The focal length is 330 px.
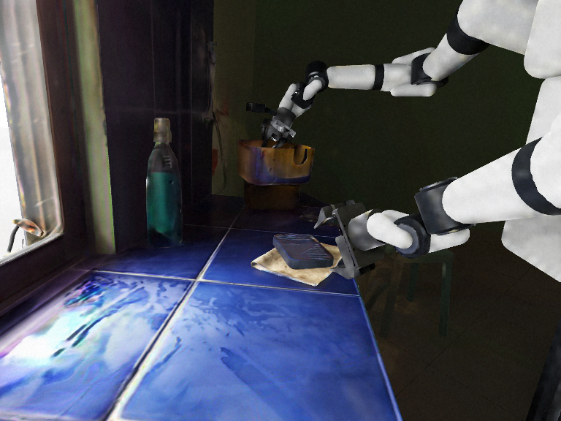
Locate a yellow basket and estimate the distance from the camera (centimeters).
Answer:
(287,171), 83.4 centimeters

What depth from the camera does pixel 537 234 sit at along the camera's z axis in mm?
493

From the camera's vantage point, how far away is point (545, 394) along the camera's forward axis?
0.605m

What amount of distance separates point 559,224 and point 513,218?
0.225 metres

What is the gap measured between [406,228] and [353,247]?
0.106 m

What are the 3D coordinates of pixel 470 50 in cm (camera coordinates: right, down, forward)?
(35.8, -30.2, 62.4)

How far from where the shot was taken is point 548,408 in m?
0.606

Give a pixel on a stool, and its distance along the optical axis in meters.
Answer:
(437, 256), 1.631 meters

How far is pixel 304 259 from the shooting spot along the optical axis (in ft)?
2.158

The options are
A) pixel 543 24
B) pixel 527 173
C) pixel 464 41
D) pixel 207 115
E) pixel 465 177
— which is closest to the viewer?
pixel 527 173

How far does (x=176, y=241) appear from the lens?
74.2 centimetres

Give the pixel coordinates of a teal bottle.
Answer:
[166,213]

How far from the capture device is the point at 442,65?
731 mm

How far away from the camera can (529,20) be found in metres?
0.530

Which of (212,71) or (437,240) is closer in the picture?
(437,240)

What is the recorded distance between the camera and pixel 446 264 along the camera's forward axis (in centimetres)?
166.7

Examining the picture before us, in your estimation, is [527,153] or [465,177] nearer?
[527,153]

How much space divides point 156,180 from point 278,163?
0.942 feet

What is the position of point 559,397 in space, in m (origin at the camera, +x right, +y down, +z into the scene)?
(0.479, 0.322, 0.570)

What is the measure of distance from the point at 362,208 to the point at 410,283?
1.656m
